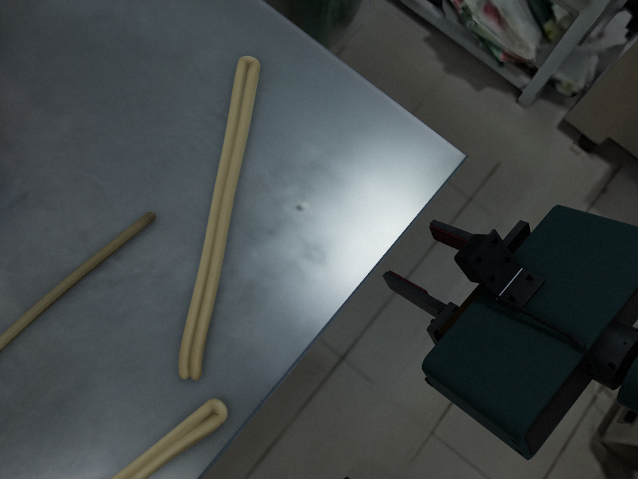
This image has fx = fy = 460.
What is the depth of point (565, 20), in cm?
116.9
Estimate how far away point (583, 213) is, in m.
0.301
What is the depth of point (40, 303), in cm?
41.9
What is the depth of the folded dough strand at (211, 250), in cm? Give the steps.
Actual size ≈ 34.5 cm
Endpoints: (187, 378), (250, 56)
Apparent size = sqrt((250 - 187)^2 + (378 - 56)^2) = 328 px
Depth = focal length * actual size / apparent size = 460 * 34.5 / 328 = 48.4 cm
